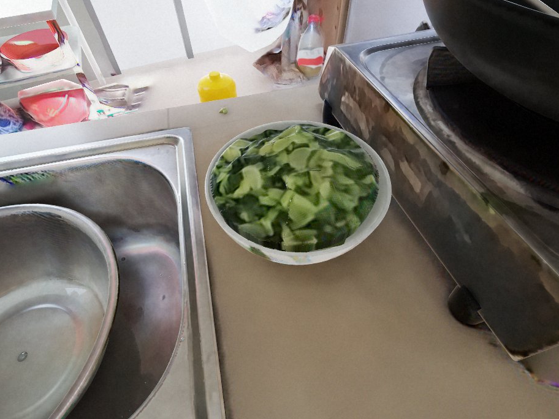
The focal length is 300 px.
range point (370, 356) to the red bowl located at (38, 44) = 1821 mm
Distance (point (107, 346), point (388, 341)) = 372 mm
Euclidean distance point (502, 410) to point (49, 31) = 1878 mm
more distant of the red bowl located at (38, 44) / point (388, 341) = the red bowl located at (38, 44)
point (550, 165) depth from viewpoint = 205 mm
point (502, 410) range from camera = 216 mm
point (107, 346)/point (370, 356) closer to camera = point (370, 356)
